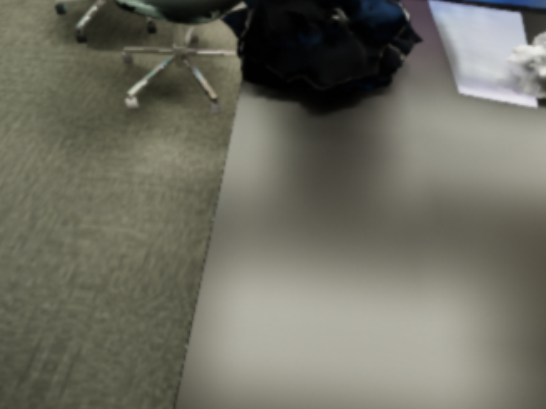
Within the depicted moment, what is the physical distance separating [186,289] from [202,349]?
836 millimetres

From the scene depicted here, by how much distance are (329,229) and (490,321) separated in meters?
0.173

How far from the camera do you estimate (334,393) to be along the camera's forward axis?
0.333 m

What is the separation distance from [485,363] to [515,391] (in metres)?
0.028

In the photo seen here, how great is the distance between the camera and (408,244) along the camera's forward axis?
430 millimetres

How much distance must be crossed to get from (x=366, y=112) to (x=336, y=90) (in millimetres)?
63

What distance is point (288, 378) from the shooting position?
13.26 inches

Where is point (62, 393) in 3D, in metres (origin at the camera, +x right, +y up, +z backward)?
(-0.557, -0.490, -0.945)

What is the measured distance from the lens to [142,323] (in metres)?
1.071

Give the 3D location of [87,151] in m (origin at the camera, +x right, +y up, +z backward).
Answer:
(-0.766, 0.219, -1.454)

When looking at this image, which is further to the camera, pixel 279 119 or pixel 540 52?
pixel 540 52

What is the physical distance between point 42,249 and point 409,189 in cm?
118.1

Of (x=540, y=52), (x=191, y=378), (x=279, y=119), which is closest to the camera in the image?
(x=191, y=378)

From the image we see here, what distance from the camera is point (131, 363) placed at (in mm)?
1004

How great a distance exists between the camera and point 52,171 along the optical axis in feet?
4.526

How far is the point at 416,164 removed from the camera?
0.505 m

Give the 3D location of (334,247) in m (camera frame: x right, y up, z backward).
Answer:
(0.062, -0.046, -0.420)

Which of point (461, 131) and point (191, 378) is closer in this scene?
point (191, 378)

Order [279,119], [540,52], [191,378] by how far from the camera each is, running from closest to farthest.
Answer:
[191,378], [279,119], [540,52]

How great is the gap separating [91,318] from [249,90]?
2.836ft

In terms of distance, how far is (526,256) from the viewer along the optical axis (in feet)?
1.421

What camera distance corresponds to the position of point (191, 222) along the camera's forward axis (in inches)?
50.73
